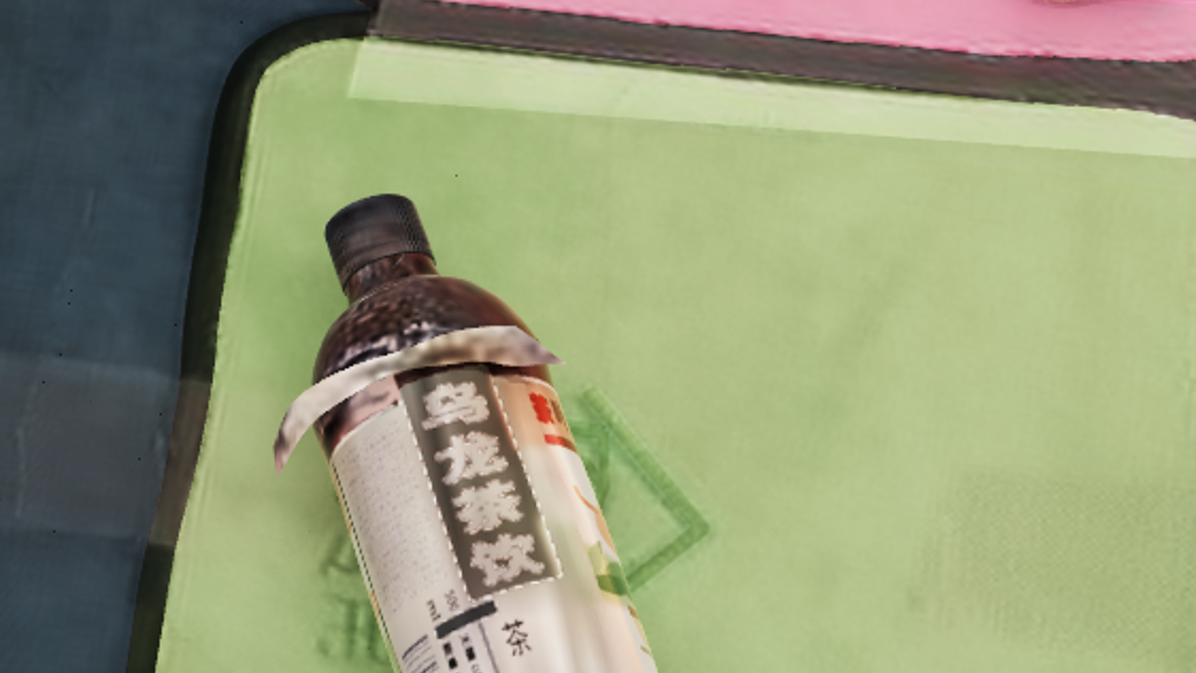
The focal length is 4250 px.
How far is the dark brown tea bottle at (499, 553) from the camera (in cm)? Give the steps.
Physical span: about 6.7 cm
Opposite edges: (374, 614), (599, 506)
Span in the image = sqrt((599 - 374)^2 + (614 - 506)^2) = 250 px
Distance from the camera = focal length * physical span / span in the image = 4250 * 6.7 / 250 = 113.9 cm
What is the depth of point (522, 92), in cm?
124.2
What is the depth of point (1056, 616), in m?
1.181
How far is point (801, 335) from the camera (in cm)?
121.3
